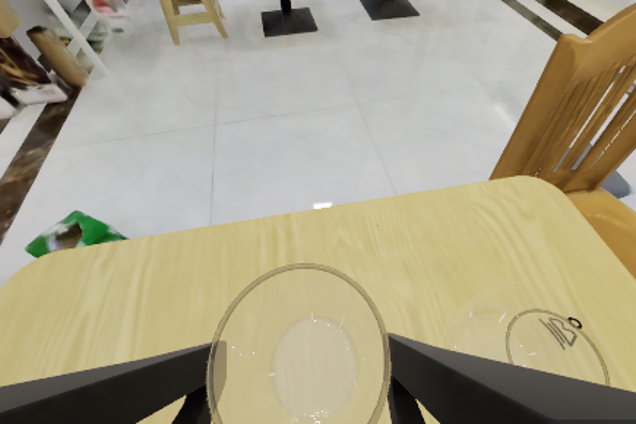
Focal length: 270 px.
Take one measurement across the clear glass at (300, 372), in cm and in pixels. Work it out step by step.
Physical size ≈ 5.3 cm
Endpoints: (206, 372), (390, 372)
Size in pixels = 390 - 206 = 184 px
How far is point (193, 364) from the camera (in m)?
0.072
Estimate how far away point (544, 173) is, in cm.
66.4
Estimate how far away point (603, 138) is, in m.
0.616
